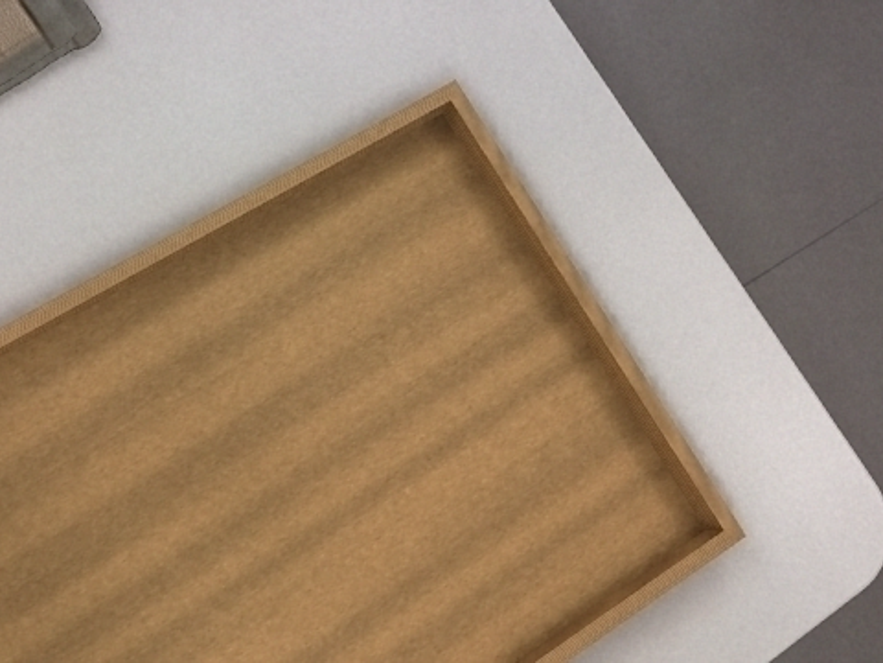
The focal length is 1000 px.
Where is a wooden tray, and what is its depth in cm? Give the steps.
Location: (499, 183)
Edges: (450, 100), (726, 534)
Span in the image = √((726 - 450)² + (534 - 100)²) = 514 px
Real span ≈ 24.6 cm
Depth = focal length · real span / span in the image = 1000 · 24.6 / 514 = 47.9 cm
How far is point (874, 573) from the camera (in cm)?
50.3
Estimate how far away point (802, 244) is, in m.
1.414
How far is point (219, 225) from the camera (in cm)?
46.6
